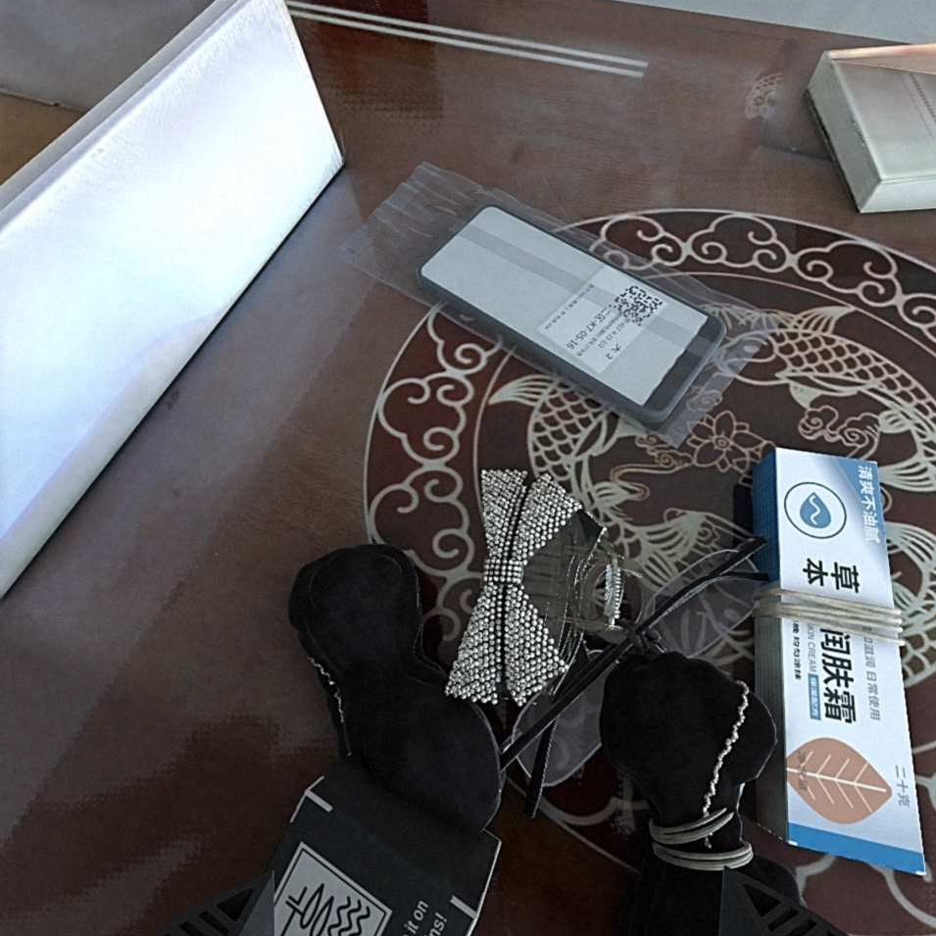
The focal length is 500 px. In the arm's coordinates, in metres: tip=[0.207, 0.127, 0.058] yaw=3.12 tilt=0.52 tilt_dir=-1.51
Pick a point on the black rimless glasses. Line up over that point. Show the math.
Black rimless glasses: pixel (689, 605)
Where the gripper would land: (513, 773)
Offset right in the picture ≈ 0.076 m
Offset up in the picture ≈ 0.063 m
Picture right, in the arm's axes = (cos(yaw), sin(yaw)) = (cos(3.12), sin(3.12)) = (-1.000, 0.022)
Picture up, in the arm's axes = (-sin(yaw), cos(yaw)) = (-0.022, -1.000)
Move = offset right × picture right + offset up × picture up = 0.076 × (-1.000, 0.022) + 0.063 × (-0.022, -1.000) = (-0.077, -0.061) m
New position = tip + move = (0.207, 0.127) + (-0.077, -0.061) = (0.130, 0.066) m
Distance to move = √((-0.077)² + (-0.061)²) = 0.098 m
Lined up before the move (within 0.02 m)? 0.098 ≥ 0.02, so no
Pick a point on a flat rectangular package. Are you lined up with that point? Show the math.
Flat rectangular package: pixel (441, 228)
Where the gripper would land: (513, 773)
Offset right in the picture ≈ -0.040 m
Offset up in the picture ≈ 0.287 m
Picture right, in the arm's axes = (cos(yaw), sin(yaw)) = (cos(3.12), sin(3.12)) = (-1.000, 0.022)
Picture up, in the arm's axes = (-sin(yaw), cos(yaw)) = (-0.022, -1.000)
Move = offset right × picture right + offset up × picture up = -0.040 × (-1.000, 0.022) + 0.287 × (-0.022, -1.000) = (0.034, -0.288) m
New position = tip + move = (0.207, 0.127) + (0.034, -0.288) = (0.241, -0.161) m
Distance to move = √(0.034² + (-0.288)²) = 0.290 m
Lined up (within 0.02 m)? 0.290 ≥ 0.02, so no
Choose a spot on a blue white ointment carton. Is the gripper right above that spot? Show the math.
Blue white ointment carton: pixel (809, 559)
Where the gripper would land: (513, 773)
Offset right in the picture ≈ 0.121 m
Offset up in the picture ≈ 0.078 m
Picture right, in the arm's axes = (cos(yaw), sin(yaw)) = (cos(3.12), sin(3.12)) = (-1.000, 0.022)
Picture up, in the arm's axes = (-sin(yaw), cos(yaw)) = (-0.022, -1.000)
Move = offset right × picture right + offset up × picture up = 0.121 × (-1.000, 0.022) + 0.078 × (-0.022, -1.000) = (-0.123, -0.075) m
New position = tip + move = (0.207, 0.127) + (-0.123, -0.075) = (0.084, 0.052) m
Distance to move = √((-0.123)² + (-0.075)²) = 0.144 m
Lined up (within 0.02 m)? 0.144 ≥ 0.02, so no
